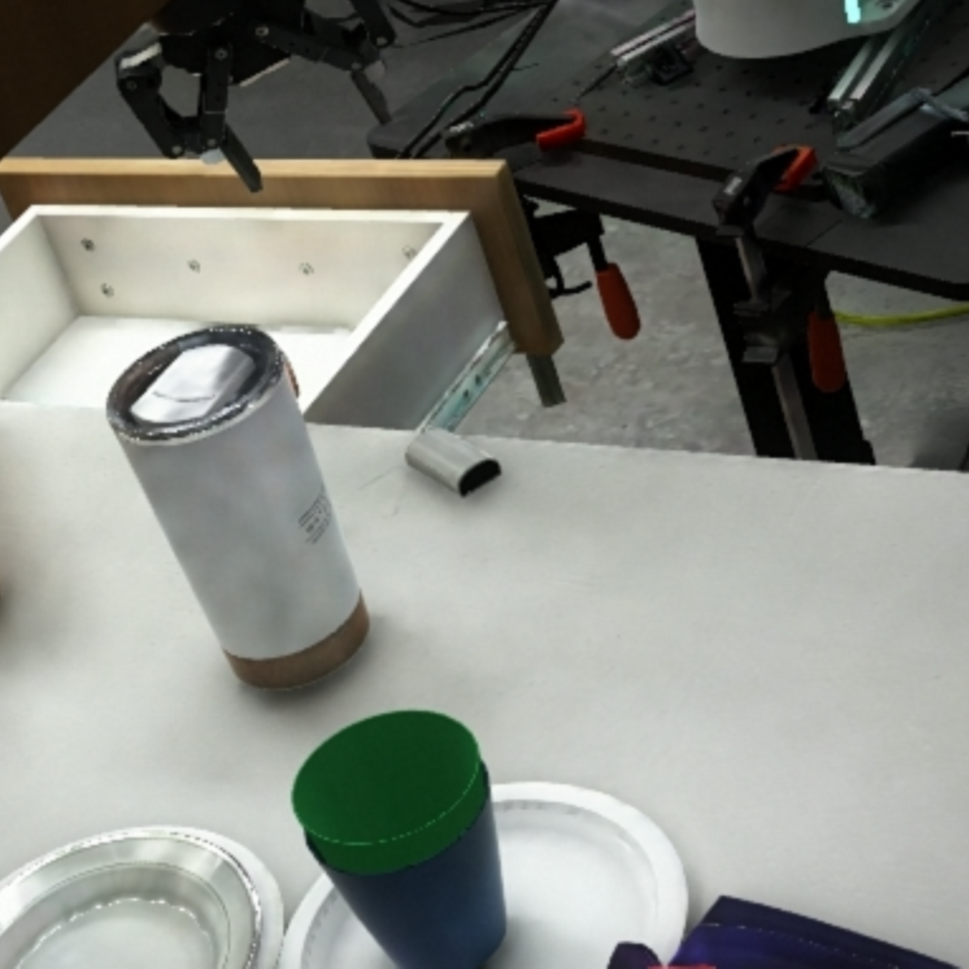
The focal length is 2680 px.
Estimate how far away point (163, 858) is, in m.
1.220
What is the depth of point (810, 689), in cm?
120.3
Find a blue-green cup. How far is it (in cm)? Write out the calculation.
Position in the image: (423, 788)
Endpoints: (306, 832), (477, 747)
Apparent span = √((477 − 306)² + (832 − 747)²) = 191 px
Actual span ≈ 8.1 cm
Distance from the camera = focal length × actual span ÷ apparent span = 2680 × 8.1 ÷ 191 = 113.7 cm
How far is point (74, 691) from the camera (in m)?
1.379
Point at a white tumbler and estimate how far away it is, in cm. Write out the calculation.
Position in the image: (274, 502)
Endpoints: (177, 560), (333, 506)
Apparent span = √((333 − 177)² + (560 − 506)²) = 165 px
Actual span ≈ 8.0 cm
Distance from the camera = focal length × actual span ÷ apparent span = 2680 × 8.0 ÷ 165 = 129.9 cm
